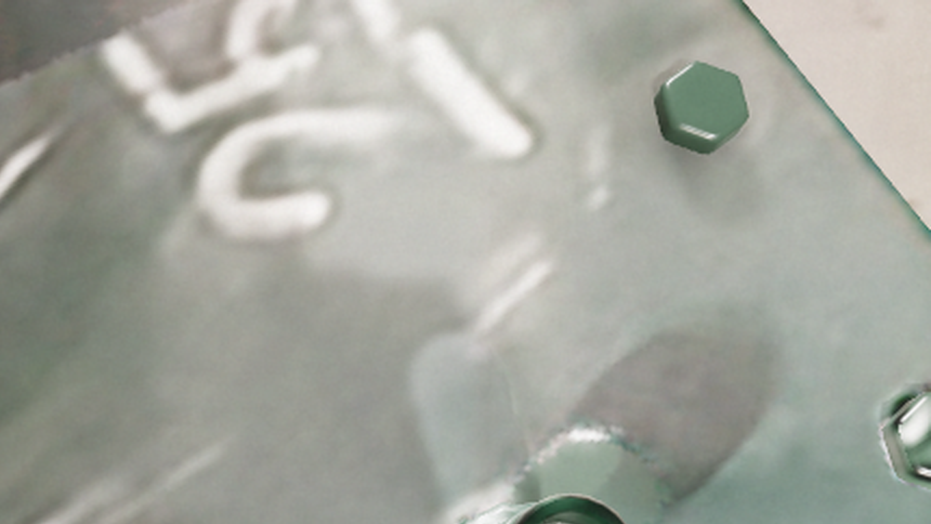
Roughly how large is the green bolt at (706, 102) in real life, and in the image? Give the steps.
Physical size ~ 1.8 cm
Edge pixels: (662, 136), (740, 78)
Apparent size = sqrt((740 - 662)**2 + (136 - 78)**2) = 97 px
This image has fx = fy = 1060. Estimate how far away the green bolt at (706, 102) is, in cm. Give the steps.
Distance = focal length * physical size / apparent size = 1060 * 1.8 / 97 = 19.7 cm
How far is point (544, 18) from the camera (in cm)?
21.0
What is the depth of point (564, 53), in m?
0.208
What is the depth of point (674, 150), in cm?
20.4
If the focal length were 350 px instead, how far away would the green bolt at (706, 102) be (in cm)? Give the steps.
Distance = focal length * physical size / apparent size = 350 * 1.8 / 97 = 6.5 cm
